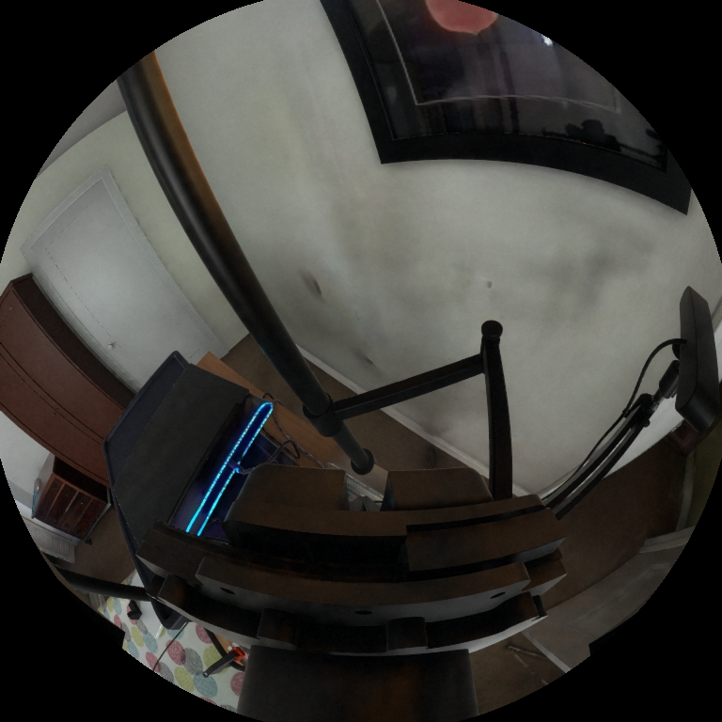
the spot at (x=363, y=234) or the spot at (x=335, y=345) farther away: The spot at (x=335, y=345)
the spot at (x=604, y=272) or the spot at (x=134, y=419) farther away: The spot at (x=134, y=419)
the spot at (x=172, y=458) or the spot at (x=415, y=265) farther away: The spot at (x=415, y=265)
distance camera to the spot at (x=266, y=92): 365 mm
